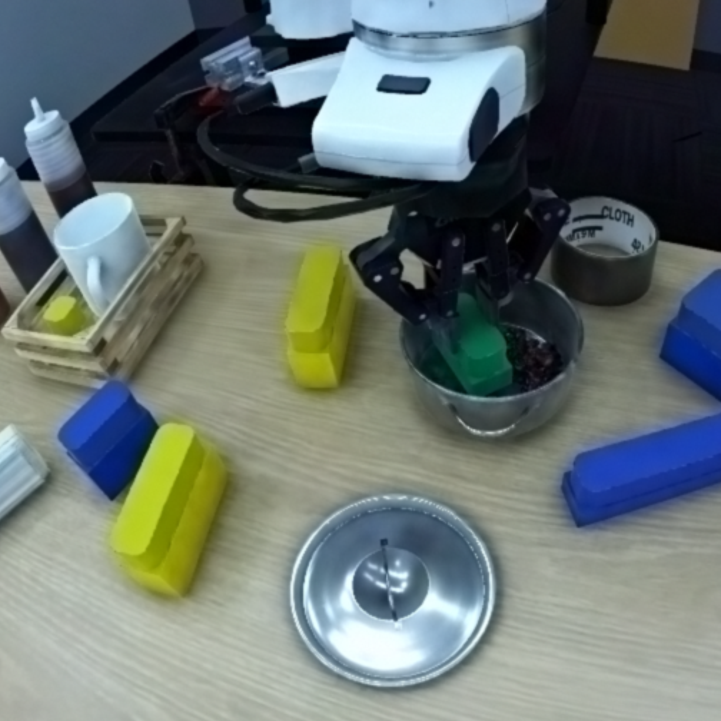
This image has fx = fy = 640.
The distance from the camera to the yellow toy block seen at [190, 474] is 0.385 m.
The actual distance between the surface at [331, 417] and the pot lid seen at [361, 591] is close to 0.138 m.
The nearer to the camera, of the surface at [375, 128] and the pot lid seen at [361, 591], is the surface at [375, 128].
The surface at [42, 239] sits 0.566 m from the camera.
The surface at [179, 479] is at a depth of 0.372 m.
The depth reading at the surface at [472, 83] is 0.228 m.
